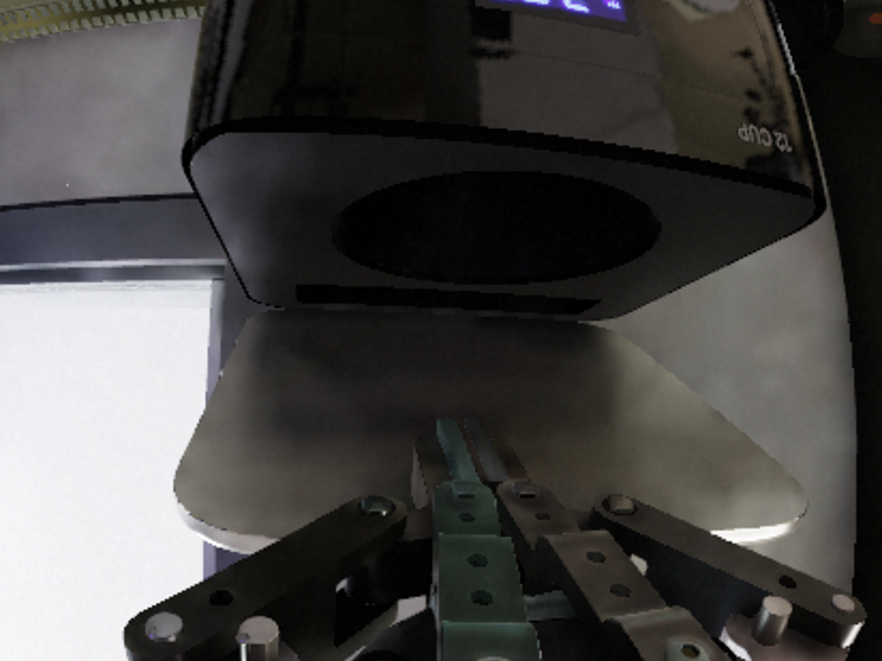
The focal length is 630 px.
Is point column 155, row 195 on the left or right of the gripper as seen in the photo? For point column 155, row 195, it's left.
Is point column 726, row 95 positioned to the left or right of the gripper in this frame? Confirmed: right.
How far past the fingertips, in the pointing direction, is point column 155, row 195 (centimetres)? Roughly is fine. 40cm in the pointing direction.
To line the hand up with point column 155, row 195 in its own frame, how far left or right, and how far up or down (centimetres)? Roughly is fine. It's 20cm left and 5cm up.
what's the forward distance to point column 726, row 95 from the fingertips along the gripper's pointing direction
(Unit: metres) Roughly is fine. Looks like 0.01m.
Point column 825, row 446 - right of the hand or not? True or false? true
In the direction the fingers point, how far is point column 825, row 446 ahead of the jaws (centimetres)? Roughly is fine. Close to 21cm.
